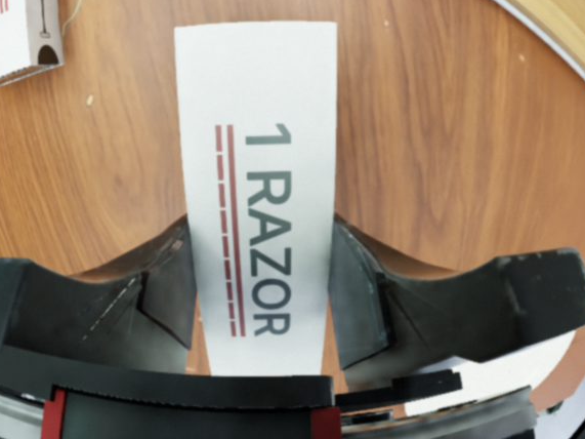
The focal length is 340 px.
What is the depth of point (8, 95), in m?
0.18
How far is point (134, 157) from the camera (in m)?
0.19
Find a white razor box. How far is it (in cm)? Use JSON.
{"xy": [258, 306], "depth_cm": 14.0}
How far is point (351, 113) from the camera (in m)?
0.18
